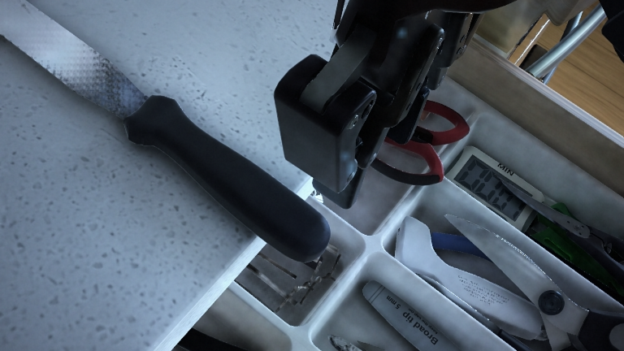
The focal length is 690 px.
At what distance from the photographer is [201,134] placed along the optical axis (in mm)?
378

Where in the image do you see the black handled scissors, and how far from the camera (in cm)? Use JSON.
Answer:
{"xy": [589, 236], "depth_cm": 57.1}

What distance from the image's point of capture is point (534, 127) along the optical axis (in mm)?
604

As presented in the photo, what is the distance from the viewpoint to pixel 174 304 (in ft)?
1.12

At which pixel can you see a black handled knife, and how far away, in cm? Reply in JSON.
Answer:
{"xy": [201, 159], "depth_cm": 36.9}

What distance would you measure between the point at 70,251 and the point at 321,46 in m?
0.21

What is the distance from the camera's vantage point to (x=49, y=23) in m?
0.41

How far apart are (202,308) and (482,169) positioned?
0.32 m

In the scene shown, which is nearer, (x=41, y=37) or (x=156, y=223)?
(x=156, y=223)

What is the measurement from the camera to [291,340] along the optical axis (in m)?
0.46

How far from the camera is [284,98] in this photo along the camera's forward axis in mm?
223

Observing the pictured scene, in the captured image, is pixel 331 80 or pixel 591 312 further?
pixel 591 312

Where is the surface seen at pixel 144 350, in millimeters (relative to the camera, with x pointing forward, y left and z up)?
(327, 80, -83)

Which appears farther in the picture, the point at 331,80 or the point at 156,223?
the point at 156,223

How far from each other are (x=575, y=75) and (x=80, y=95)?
1.69 meters

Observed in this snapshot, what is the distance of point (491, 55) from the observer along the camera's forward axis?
587 mm

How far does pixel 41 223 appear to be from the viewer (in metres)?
0.35

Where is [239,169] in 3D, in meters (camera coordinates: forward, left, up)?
(0.370, 0.039, 0.003)

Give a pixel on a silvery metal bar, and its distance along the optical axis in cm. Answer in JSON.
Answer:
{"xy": [548, 60], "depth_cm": 69.5}

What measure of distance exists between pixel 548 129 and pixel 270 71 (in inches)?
11.14

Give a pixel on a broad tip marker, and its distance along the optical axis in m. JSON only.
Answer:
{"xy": [390, 301], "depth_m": 0.520}
